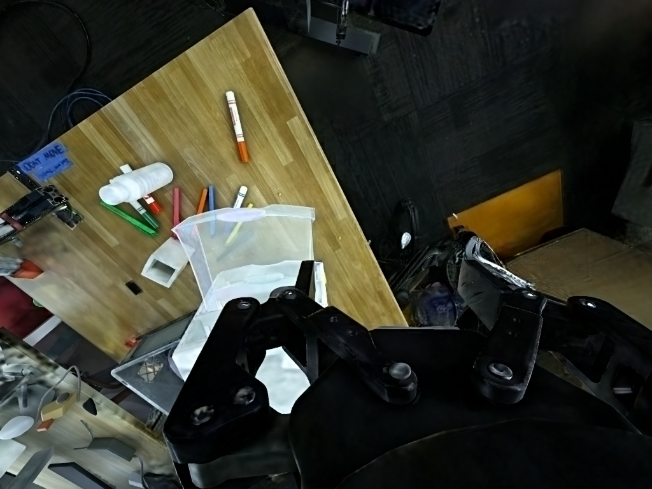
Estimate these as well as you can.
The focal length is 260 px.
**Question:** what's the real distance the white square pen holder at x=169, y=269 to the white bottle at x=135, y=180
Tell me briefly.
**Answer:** Somewhere around 265 mm.

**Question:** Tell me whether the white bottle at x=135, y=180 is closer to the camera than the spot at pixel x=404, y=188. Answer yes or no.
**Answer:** Yes.

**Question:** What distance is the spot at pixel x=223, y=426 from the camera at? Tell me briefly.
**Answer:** 61 mm or so.

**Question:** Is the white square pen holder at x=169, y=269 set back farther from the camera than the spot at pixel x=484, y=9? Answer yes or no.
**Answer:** No.

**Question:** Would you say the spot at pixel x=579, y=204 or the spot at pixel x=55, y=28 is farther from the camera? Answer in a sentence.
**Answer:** The spot at pixel x=579, y=204 lies farther out.

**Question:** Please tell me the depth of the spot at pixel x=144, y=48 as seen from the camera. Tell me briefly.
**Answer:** Around 1097 mm.

